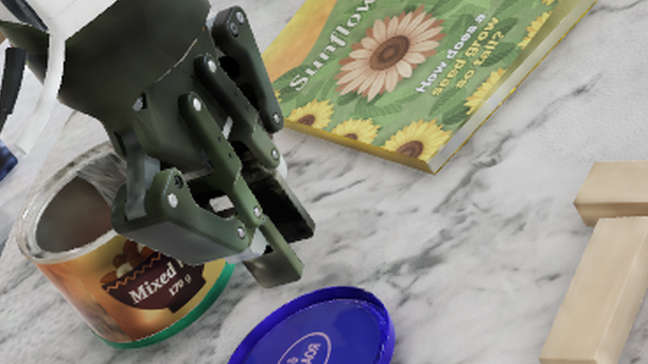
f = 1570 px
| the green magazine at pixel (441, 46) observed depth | 81 centimeters |
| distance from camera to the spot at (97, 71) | 60 centimeters |
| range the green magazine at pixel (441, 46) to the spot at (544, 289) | 20 centimeters |
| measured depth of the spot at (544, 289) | 65 centimeters |
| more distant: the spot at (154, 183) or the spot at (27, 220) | the spot at (27, 220) |
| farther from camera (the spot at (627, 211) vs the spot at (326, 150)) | the spot at (326, 150) |
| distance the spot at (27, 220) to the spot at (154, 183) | 18 centimeters |
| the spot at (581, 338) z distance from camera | 60 centimeters |
